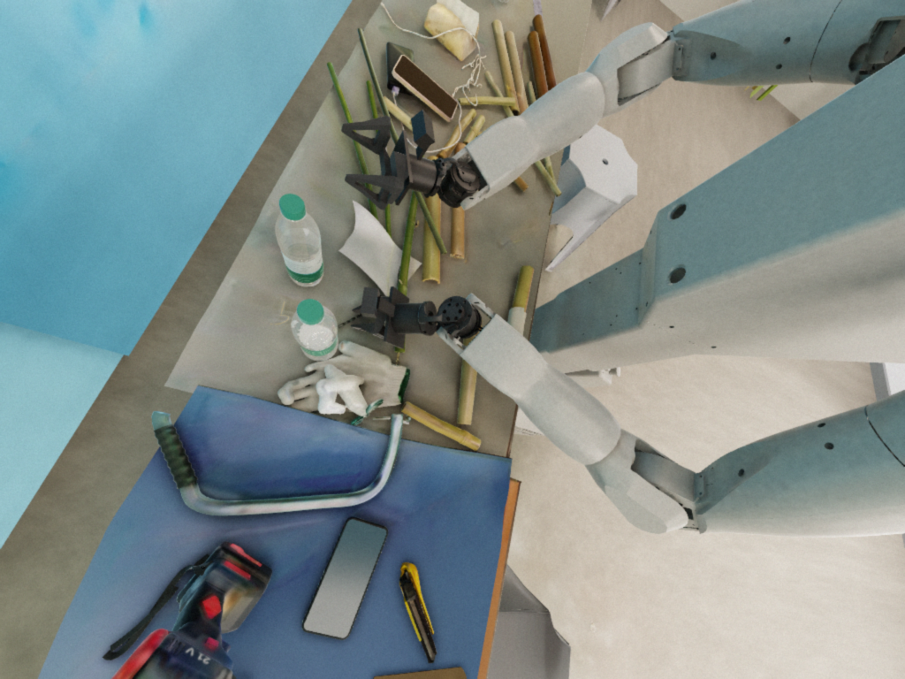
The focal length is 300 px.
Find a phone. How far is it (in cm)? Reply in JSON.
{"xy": [337, 602], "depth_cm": 48.2}
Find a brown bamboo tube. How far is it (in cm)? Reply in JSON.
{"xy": [549, 72], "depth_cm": 94.8}
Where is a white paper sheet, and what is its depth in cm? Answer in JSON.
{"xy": [386, 264], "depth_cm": 65.1}
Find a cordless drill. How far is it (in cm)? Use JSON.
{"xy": [201, 657], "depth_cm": 29.0}
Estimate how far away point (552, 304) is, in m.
0.853
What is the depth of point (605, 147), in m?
1.367
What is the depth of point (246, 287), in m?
0.553
